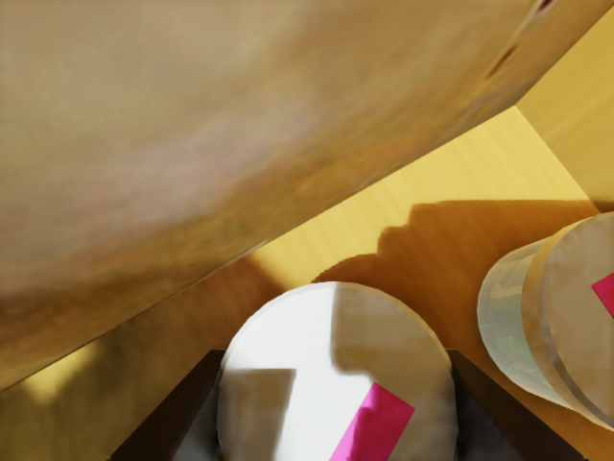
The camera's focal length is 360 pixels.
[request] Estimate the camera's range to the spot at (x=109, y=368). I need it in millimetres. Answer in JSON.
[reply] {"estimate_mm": 126}
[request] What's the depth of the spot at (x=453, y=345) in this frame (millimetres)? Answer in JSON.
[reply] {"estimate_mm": 129}
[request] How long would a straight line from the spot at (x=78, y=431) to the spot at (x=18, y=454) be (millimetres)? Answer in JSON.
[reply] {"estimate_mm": 20}
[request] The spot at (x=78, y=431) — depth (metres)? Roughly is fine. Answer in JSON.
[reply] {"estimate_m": 0.12}
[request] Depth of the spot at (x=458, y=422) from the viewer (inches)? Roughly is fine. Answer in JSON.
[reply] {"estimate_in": 3}
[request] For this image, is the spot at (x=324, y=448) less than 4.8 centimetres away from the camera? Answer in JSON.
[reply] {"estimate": false}
